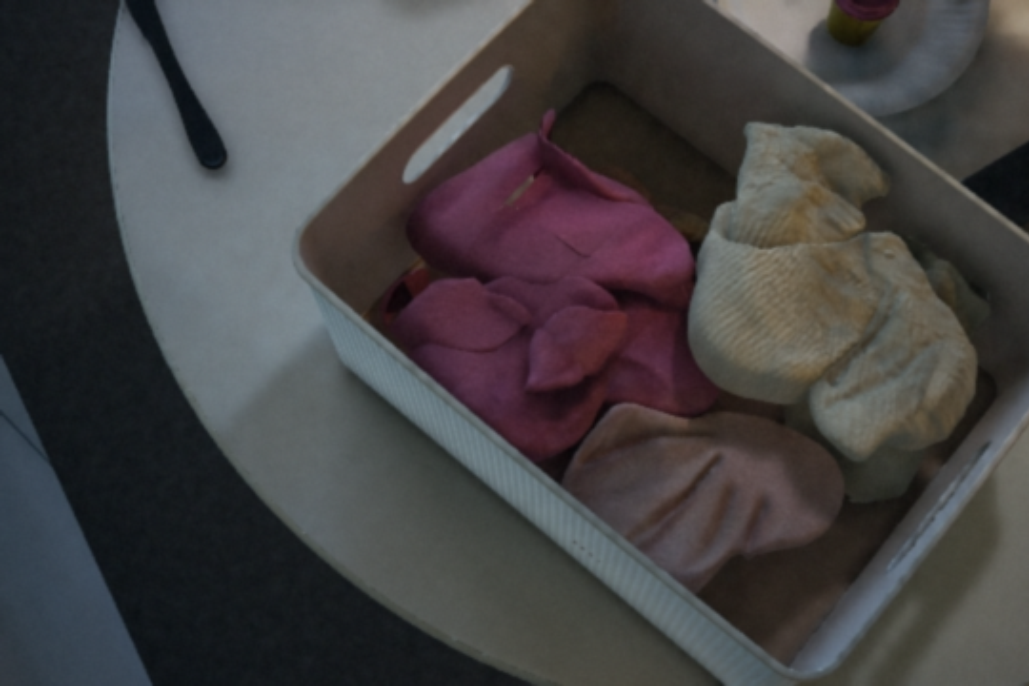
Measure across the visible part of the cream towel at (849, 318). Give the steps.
Physical size ~ 19.1 cm
Opposite edges: (718, 206), (963, 417)
Size in pixels = sqrt((963 - 718)**2 + (417 - 206)**2) = 323 px
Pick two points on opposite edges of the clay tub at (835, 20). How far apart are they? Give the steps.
Physical size ~ 3.5 cm
Opposite edges: (827, 19), (874, 34)
Size in pixels = sqrt((874 - 827)**2 + (34 - 19)**2) = 49 px
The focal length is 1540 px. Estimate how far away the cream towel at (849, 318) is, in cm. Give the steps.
Distance = focal length * physical size / size in pixels = 1540 * 19.1 / 323 = 91.1 cm
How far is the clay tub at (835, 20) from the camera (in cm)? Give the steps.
Distance = focal length * physical size / size in pixels = 1540 * 3.5 / 49 = 110.0 cm
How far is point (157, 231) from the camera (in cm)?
102.7
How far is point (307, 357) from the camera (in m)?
1.003
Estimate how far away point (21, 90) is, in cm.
225.4
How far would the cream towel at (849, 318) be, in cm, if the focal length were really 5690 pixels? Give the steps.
Distance = focal length * physical size / size in pixels = 5690 * 19.1 / 323 = 336.5 cm
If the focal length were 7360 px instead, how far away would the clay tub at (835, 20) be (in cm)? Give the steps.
Distance = focal length * physical size / size in pixels = 7360 * 3.5 / 49 = 525.7 cm
